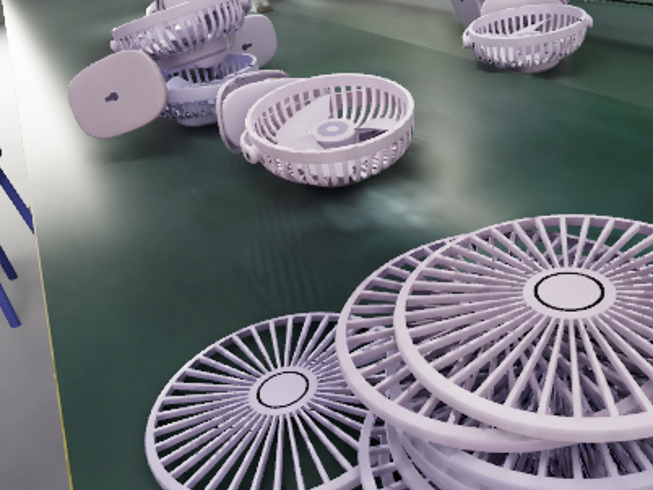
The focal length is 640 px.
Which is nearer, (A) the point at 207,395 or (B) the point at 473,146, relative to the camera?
(A) the point at 207,395

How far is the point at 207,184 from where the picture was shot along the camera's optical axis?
60.5 centimetres

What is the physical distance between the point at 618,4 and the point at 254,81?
0.690 meters

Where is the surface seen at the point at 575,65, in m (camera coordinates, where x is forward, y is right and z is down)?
(0.758, 0.303, -0.219)

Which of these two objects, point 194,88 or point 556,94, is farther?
point 194,88

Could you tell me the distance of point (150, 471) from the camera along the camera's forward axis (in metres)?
0.307

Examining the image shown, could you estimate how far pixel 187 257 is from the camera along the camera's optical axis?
487 millimetres

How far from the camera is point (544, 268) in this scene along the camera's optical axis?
262 millimetres

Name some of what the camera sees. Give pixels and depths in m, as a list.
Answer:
- grille [426,461]: 0.220 m
- white fan [135,99]: 0.669 m

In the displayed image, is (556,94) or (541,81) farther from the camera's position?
(541,81)

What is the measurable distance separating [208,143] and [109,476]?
1.475 ft

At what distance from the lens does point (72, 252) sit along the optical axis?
1.740 feet

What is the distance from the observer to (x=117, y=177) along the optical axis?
0.661m

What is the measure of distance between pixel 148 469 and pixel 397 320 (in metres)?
0.145

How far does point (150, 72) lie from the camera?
2.155ft

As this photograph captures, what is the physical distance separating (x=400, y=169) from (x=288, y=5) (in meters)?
1.056

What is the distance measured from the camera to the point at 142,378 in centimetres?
37.0

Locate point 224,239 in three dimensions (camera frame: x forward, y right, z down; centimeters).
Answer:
(50.1, -7.6, -0.4)
